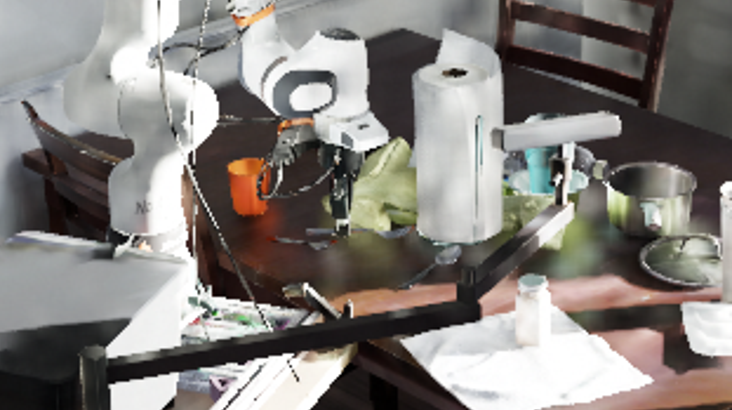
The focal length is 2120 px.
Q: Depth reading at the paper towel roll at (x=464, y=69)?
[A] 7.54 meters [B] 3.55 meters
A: [B]
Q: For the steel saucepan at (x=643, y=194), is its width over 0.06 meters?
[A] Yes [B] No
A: [A]
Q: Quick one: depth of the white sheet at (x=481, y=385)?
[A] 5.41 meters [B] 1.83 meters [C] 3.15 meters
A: [C]
